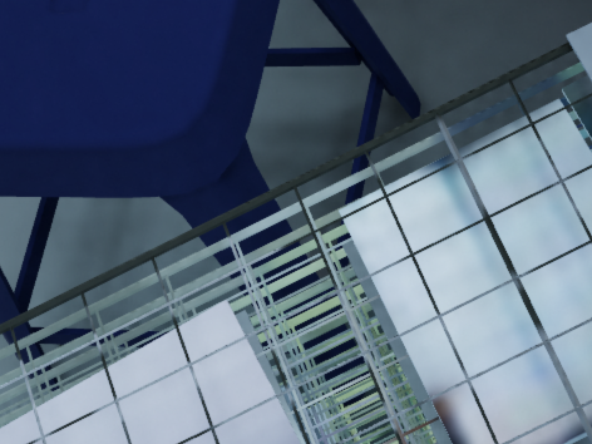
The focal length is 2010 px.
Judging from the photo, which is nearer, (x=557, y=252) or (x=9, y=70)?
(x=557, y=252)

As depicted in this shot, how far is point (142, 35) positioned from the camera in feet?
5.625

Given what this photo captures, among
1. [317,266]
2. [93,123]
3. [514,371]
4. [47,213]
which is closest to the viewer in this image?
[514,371]

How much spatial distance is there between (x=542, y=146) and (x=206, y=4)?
1.400 feet

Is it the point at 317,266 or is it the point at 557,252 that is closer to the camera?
the point at 557,252

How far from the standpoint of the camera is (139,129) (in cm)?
166.1

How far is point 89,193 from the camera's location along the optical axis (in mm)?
1716

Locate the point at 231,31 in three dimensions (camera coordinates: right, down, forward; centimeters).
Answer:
(-5.4, -16.0, 169.5)

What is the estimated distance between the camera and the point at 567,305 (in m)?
1.340

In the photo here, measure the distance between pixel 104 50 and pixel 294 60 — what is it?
1.340ft

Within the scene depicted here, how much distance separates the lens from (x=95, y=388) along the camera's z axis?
141.8 centimetres

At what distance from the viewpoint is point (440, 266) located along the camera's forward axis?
1.385 m

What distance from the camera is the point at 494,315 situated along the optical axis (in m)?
1.352

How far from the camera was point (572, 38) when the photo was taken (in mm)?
1416

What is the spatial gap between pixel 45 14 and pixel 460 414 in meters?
0.629

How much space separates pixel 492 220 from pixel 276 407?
0.197 m

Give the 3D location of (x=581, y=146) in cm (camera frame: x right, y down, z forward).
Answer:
(19.9, -5.3, 140.0)

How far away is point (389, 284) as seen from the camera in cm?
139.0

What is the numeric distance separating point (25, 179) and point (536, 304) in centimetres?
55.1

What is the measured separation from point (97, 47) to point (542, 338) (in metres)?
0.575

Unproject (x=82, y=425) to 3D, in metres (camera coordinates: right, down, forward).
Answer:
(-0.149, 0.142, 1.406)

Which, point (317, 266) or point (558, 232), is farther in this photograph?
point (317, 266)

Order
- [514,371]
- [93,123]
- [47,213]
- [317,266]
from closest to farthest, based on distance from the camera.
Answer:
[514,371], [317,266], [93,123], [47,213]
